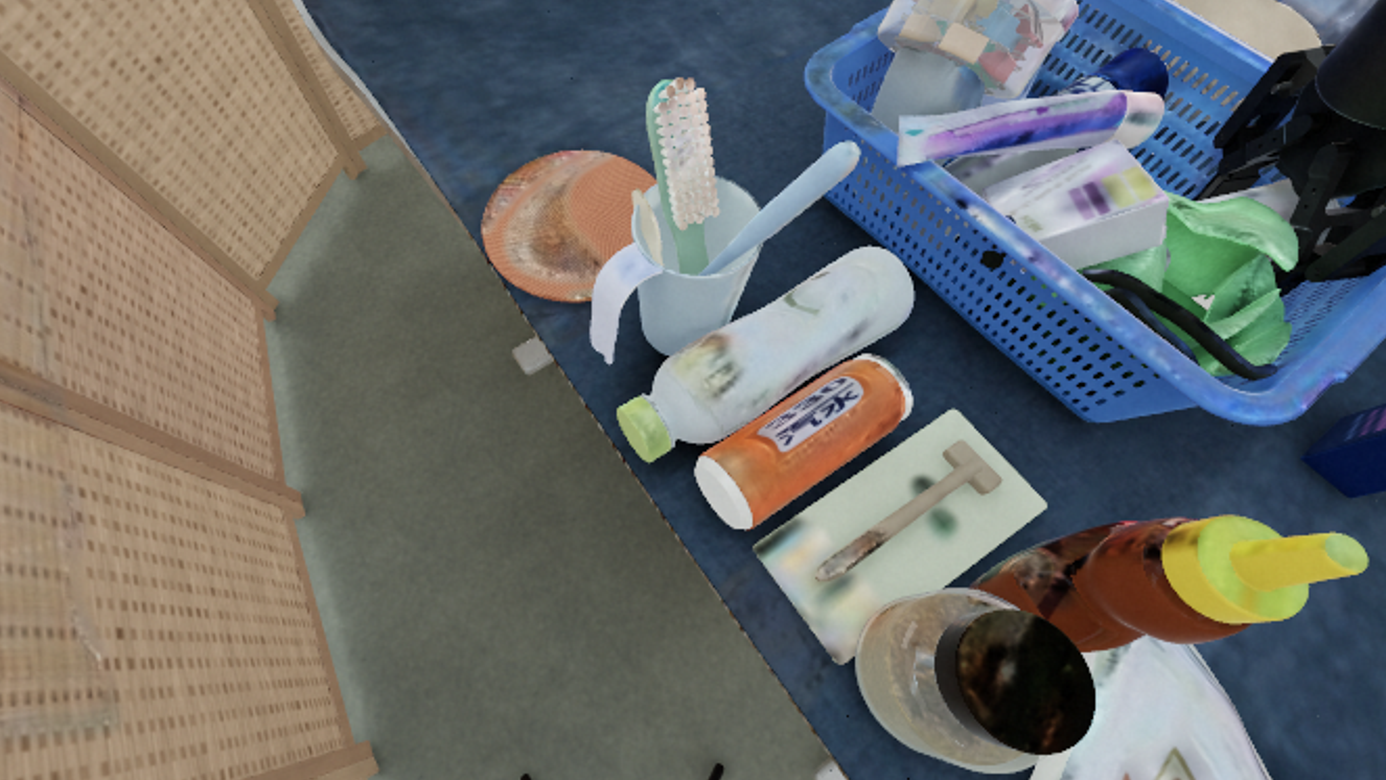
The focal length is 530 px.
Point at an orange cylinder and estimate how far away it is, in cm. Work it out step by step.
Location: (774, 459)
Edge pixels: (708, 503), (902, 374)
Size in pixels = sqrt((902 - 708)^2 + (503 - 374)^2) = 233 px
Actual size ≈ 14.6 cm
Depth = focal length * actual size / size in pixels = 530 * 14.6 / 233 = 33.2 cm
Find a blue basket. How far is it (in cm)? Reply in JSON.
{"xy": [1374, 300], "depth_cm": 29.0}
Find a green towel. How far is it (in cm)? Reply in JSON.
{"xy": [1232, 325], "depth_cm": 28.9}
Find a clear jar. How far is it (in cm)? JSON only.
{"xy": [899, 670], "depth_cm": 26.4}
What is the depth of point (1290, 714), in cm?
31.2
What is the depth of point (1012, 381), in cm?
39.1
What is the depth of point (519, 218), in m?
0.44
